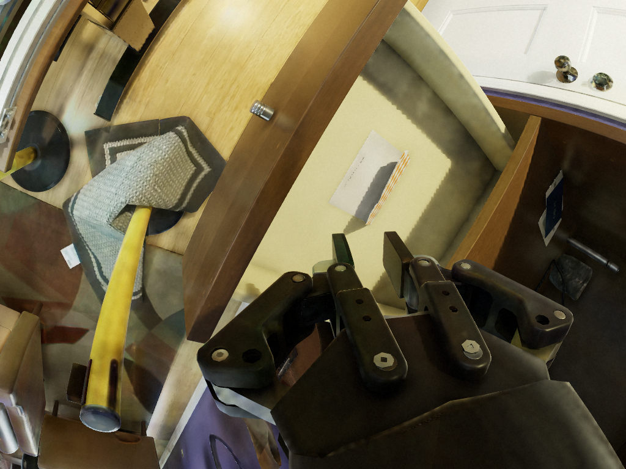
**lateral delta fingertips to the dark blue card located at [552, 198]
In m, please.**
0.300 right

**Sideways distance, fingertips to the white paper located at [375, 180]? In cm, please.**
4.4 right

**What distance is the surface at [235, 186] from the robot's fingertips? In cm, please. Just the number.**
11.6

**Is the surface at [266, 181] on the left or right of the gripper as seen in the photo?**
left

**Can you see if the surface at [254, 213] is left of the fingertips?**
Yes.

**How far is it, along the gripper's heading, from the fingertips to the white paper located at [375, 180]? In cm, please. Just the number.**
17.8

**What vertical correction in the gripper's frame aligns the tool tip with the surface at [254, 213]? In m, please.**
0.015 up

